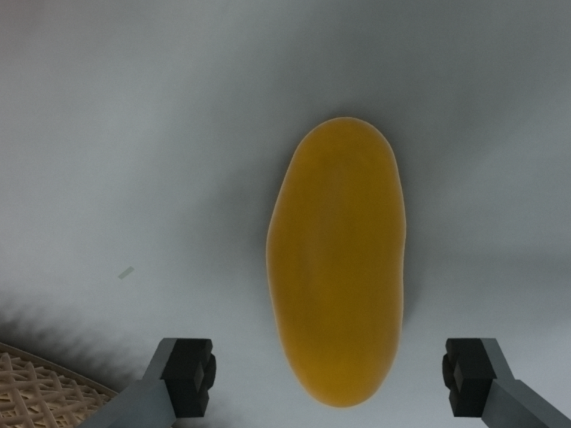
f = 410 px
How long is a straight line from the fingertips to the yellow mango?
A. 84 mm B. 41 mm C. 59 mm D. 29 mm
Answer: D
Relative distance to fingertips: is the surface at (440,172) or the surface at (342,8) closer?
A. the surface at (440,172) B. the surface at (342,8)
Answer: A
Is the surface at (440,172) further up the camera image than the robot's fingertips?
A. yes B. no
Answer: A
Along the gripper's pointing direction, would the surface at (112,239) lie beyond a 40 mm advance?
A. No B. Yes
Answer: B
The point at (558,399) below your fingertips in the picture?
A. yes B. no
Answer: A
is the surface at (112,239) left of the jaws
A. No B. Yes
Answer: B
